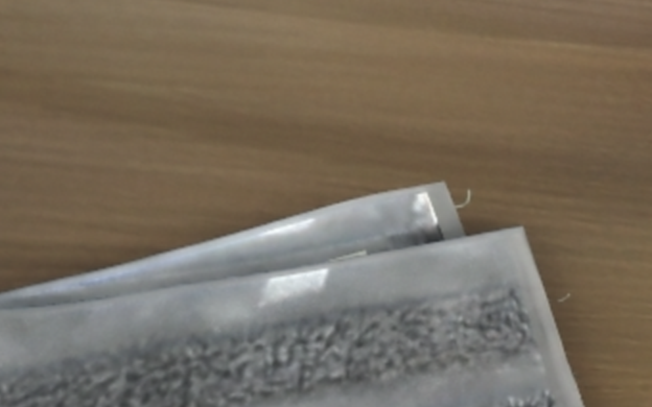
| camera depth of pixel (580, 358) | 8.9 inches |
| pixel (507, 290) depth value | 8.2 inches |
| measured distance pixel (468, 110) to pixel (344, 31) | 1.6 inches |
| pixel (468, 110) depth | 9.5 inches |
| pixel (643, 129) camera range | 9.8 inches |
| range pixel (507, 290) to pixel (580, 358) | 1.4 inches |
